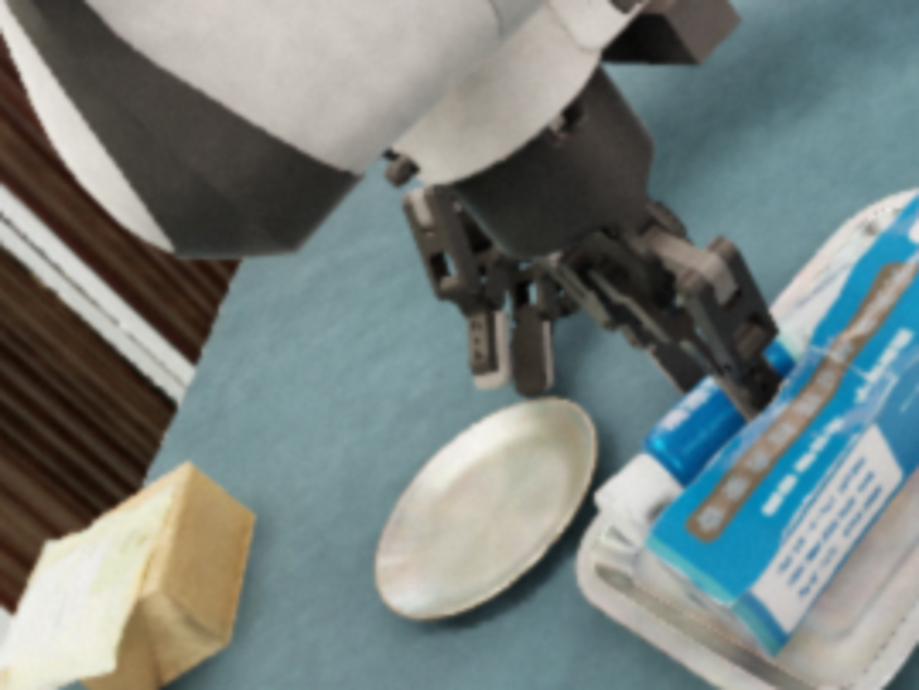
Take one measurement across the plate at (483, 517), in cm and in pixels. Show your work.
True size: about 13.8 cm
Edges: (386, 607), (584, 410)
Size in pixels = sqrt((584 - 386)^2 + (607 - 410)^2) = 279 px
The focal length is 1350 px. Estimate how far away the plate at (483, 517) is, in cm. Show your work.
Distance from the camera = focal length * true size / size in pixels = 1350 * 13.8 / 279 = 66.8 cm
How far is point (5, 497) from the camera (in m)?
1.02
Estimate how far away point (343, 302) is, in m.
1.01
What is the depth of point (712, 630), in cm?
53.1
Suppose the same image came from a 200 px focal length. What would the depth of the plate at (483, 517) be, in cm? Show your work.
Distance from the camera = focal length * true size / size in pixels = 200 * 13.8 / 279 = 9.9 cm
